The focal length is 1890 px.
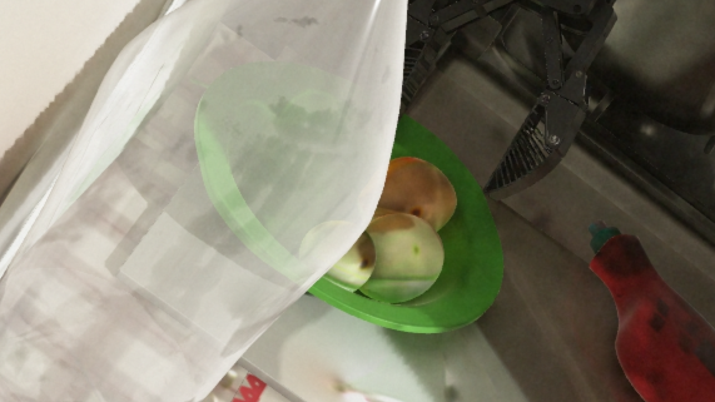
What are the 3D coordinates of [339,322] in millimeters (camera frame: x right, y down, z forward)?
(-10, 68, 1063)

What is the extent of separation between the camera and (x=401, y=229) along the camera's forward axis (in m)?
1.08

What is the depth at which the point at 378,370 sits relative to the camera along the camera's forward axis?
1.05 meters

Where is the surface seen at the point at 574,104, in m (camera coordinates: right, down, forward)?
(0.127, -0.057, 1.108)

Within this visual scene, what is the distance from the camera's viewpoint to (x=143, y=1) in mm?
660

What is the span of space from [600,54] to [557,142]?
20.2 cm

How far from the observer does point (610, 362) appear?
1182 millimetres

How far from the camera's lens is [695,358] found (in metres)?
1.13

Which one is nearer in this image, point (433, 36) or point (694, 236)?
point (433, 36)

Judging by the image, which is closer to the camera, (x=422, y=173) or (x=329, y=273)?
(x=329, y=273)

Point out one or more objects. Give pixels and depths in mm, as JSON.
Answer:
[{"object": "clear bottle", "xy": [224, 243], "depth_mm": 669}]

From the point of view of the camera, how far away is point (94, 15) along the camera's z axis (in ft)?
1.89

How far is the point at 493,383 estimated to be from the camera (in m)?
1.10

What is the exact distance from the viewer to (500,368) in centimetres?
111.5

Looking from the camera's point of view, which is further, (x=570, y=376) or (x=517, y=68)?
(x=517, y=68)

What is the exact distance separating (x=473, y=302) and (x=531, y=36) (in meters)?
0.34

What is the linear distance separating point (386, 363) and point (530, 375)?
0.363ft

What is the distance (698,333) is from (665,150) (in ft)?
0.77
